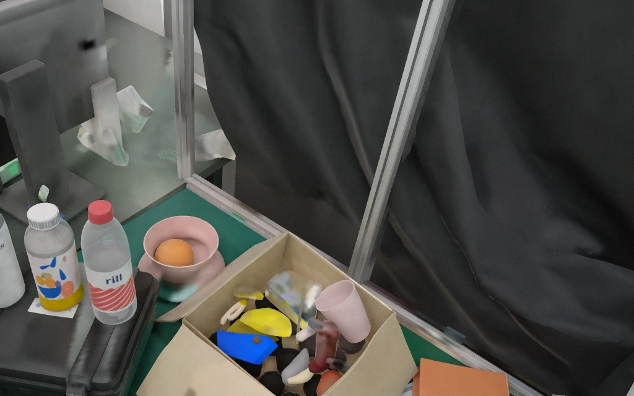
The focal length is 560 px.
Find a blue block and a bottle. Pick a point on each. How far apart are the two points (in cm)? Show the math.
Blue block: pixel (252, 343), depth ≈ 89.3 cm
Bottle: pixel (56, 257), depth ≈ 78.3 cm
Gap in the image plane ≈ 30.2 cm
Depth gap = 89.3 - 78.3 = 11.0 cm
Total distance = sqrt(gap in the image plane^2 + depth gap^2) = sqrt(30.2^2 + 11.0^2) = 32.1 cm
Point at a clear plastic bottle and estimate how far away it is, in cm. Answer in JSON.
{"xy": [106, 258], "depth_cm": 74.8}
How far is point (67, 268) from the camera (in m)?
0.812
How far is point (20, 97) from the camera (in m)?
0.959
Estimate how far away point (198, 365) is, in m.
0.833
